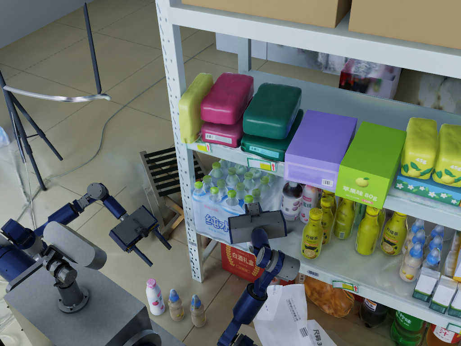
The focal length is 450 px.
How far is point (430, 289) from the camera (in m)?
1.415
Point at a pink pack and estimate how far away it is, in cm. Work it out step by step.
Pixel: (218, 104)
Endpoints: (210, 88), (245, 108)
Size in pixels = sqrt((245 - 210)^2 + (108 - 88)^2) = 40 px
Physical size ≈ 12.7 cm
Depth = focal length * physical size / size in pixels = 450 * 12.7 / 40 = 142.9 cm
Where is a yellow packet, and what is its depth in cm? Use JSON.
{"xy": [417, 138], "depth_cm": 119.8}
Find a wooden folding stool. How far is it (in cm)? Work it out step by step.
Pixel: (160, 201)
Endpoints: (157, 151), (169, 240)
Size in pixels = sqrt((169 - 157)^2 + (240 - 151)^2) = 90 px
Physical size ≈ 42.9 cm
Depth = focal length * physical size / size in pixels = 450 * 42.9 / 90 = 214.5 cm
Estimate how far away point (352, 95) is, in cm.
163.3
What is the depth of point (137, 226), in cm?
160.4
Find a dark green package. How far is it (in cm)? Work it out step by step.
Pixel: (271, 108)
Endpoints: (248, 106), (296, 114)
Size in pixels = sqrt((296 - 248)^2 + (114 - 106)^2) = 49 px
Physical size ≈ 15.1 cm
Depth = focal length * physical size / size in pixels = 450 * 15.1 / 49 = 138.7 cm
